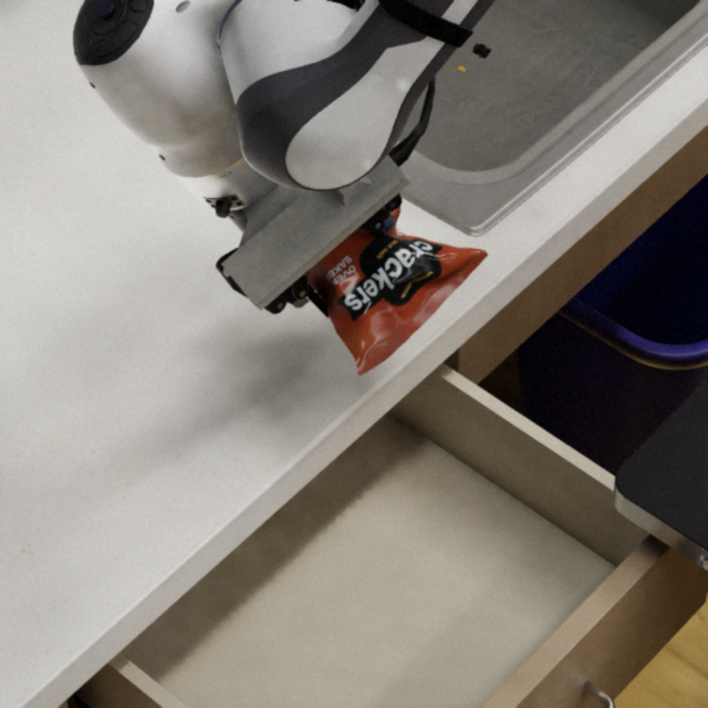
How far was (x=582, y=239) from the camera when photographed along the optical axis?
192.2 centimetres

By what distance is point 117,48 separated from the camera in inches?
53.47

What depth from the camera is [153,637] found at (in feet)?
5.721

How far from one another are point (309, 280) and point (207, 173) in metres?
0.212

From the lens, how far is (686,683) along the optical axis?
8.223 ft

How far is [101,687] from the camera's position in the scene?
1.665 m

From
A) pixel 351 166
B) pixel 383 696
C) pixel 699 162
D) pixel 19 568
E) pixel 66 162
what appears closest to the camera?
pixel 351 166

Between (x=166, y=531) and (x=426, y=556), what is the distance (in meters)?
0.267

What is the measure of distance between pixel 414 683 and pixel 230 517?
0.215 metres

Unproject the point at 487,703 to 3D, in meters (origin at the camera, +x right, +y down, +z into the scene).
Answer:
(0.094, 0.247, 1.559)

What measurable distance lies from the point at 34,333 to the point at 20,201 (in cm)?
14.6

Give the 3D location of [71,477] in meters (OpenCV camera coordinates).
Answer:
(-0.210, 0.092, 1.642)

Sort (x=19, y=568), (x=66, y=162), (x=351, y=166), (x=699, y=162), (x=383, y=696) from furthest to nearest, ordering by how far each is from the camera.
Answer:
(x=699, y=162)
(x=66, y=162)
(x=383, y=696)
(x=19, y=568)
(x=351, y=166)

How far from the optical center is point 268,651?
1.733 meters

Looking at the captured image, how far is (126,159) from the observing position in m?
1.856

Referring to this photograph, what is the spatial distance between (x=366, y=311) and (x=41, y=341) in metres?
0.279

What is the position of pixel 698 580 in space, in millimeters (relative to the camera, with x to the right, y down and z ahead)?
(272, 179, 1742)

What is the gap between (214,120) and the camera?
141.5 cm

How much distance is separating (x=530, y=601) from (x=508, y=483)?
0.108 metres

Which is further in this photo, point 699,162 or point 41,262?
point 699,162

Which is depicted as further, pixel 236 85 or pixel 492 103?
pixel 492 103

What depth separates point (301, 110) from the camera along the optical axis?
1.314 metres

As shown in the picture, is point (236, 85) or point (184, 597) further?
point (184, 597)
